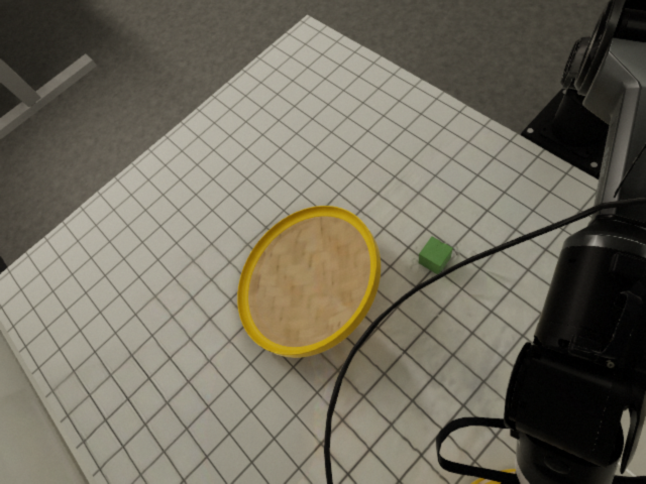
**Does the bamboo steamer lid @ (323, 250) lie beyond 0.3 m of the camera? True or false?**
True.

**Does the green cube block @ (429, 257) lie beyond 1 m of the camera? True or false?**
False.

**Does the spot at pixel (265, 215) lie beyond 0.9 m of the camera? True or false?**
False.

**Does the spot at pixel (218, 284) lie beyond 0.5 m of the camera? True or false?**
True.

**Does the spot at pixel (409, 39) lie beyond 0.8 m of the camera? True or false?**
True.

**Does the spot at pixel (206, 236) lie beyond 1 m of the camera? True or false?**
False.

